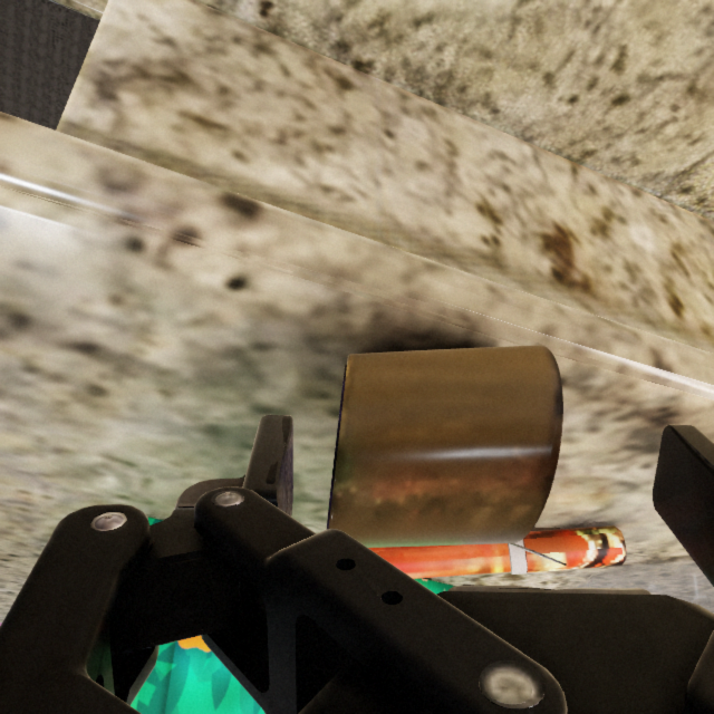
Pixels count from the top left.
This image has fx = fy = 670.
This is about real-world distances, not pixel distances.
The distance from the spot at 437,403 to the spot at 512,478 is 25 mm.
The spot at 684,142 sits 274 mm from the camera.
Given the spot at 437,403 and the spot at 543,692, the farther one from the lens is the spot at 437,403.
